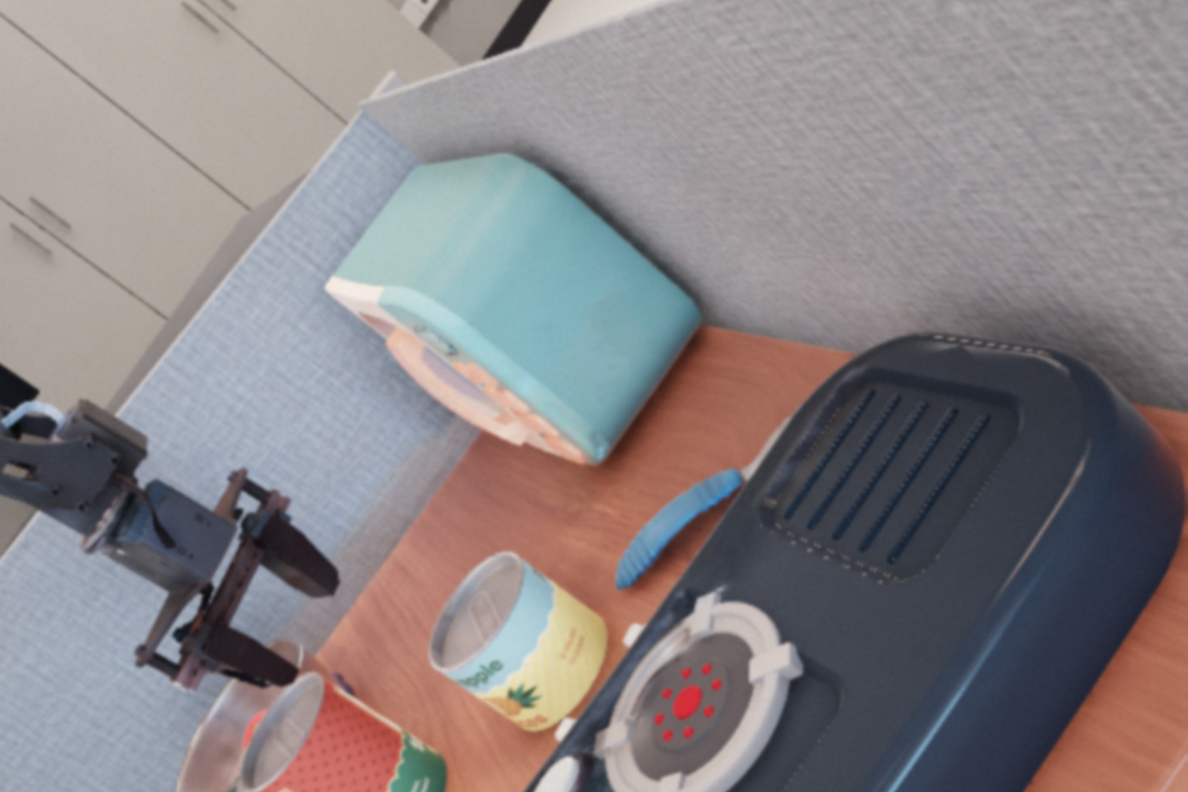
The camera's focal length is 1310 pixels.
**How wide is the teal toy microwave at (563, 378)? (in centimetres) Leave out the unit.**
14.1

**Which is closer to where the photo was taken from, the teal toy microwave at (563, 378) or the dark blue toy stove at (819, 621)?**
dark blue toy stove

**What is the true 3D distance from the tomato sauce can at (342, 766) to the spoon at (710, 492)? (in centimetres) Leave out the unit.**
21.7

